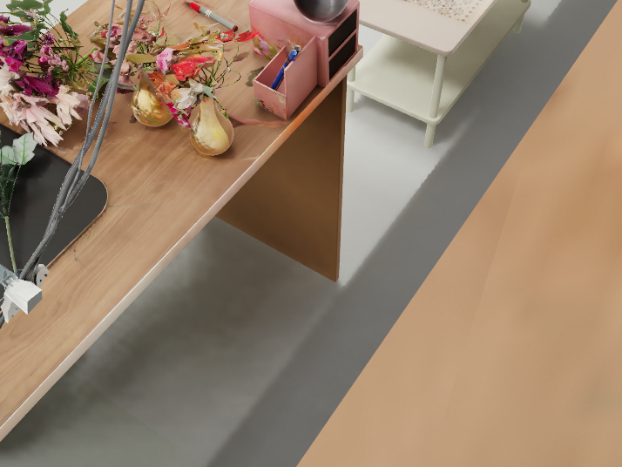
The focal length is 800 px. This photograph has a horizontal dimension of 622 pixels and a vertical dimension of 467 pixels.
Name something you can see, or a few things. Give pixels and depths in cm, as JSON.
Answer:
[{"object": "flower bouquet", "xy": [123, 76], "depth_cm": 114.2}]

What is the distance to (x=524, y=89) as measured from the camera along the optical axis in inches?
93.89

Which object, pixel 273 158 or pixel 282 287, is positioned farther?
pixel 282 287

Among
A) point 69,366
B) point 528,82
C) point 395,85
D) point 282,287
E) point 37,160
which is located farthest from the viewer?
point 528,82

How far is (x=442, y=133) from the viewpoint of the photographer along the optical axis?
7.485 ft

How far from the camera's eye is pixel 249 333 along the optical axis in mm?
1903

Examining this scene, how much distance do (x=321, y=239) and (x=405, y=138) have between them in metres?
0.543

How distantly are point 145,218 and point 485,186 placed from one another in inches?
48.24

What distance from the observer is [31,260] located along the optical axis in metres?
0.939

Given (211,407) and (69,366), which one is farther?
(211,407)

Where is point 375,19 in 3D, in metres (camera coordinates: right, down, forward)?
(0.165, -0.544, 2.026)

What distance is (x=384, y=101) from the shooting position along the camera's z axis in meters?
2.199

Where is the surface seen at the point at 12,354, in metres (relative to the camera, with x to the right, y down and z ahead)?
(-0.396, 0.160, 1.046)

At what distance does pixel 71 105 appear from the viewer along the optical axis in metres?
1.196

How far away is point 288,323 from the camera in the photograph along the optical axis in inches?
75.50

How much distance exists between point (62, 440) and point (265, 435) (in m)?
0.449

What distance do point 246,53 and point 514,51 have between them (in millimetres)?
1345

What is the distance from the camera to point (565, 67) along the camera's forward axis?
2439 mm
